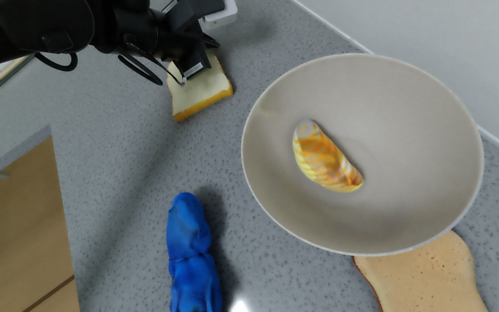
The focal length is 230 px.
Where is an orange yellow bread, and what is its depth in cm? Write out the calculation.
Pixel: (307, 153)
Edge pixels: (294, 131), (348, 192)
Size in pixels = sqrt((348 - 294)^2 + (192 - 131)^2) = 81 px
Actual size ≈ 9.2 cm
Distance = focal length * actual size / size in pixels = 230 * 9.2 / 81 = 26.1 cm
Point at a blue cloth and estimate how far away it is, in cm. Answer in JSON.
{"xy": [190, 222], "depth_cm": 25.4}
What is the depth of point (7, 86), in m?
0.60
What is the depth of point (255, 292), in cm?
26.2
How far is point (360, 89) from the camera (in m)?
0.26
